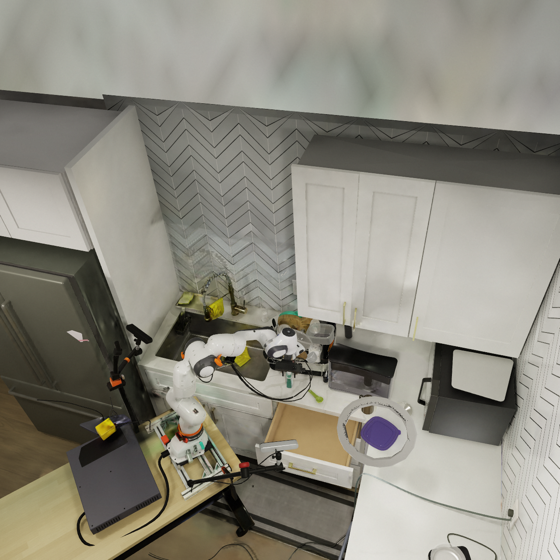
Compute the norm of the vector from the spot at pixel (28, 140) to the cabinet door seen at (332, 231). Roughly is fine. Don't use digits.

One hundred fifty-two centimetres

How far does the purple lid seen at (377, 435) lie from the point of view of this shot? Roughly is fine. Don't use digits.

Two hundred sixty-five centimetres

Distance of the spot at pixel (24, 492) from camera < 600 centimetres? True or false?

True

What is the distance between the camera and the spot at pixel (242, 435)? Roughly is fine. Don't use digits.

Three hundred thirty centimetres

